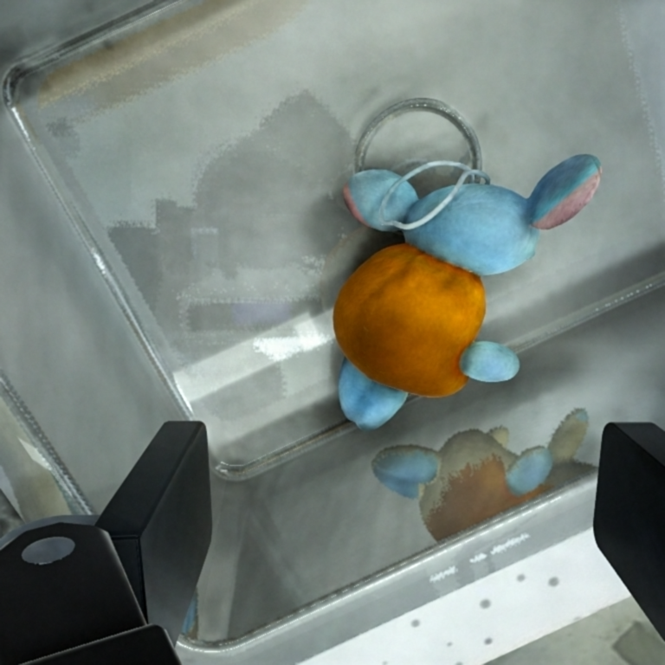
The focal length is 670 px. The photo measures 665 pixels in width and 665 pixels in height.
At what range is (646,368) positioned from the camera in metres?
0.193

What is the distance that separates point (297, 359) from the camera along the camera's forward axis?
0.223 meters

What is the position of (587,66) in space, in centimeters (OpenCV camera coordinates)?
(7.9, -8.2, 20.8)

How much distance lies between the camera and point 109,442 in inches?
6.80

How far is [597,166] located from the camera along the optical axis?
0.534 feet

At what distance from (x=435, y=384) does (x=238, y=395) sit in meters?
0.070

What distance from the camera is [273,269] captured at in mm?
214

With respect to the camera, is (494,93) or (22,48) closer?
(22,48)

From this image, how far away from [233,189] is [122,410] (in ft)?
0.243

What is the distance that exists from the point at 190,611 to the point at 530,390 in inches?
4.61

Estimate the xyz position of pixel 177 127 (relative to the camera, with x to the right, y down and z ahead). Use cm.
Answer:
(-4.6, -6.1, 19.9)

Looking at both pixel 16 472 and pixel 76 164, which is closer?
pixel 16 472

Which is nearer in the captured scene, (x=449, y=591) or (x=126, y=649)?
(x=126, y=649)

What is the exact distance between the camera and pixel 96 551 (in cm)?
6.6

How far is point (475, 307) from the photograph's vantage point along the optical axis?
183mm

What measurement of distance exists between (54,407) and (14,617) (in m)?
0.108

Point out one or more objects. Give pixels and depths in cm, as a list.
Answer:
- blue orange plush toy (435, 302): 17.9 cm

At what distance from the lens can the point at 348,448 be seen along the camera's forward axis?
22.1 centimetres
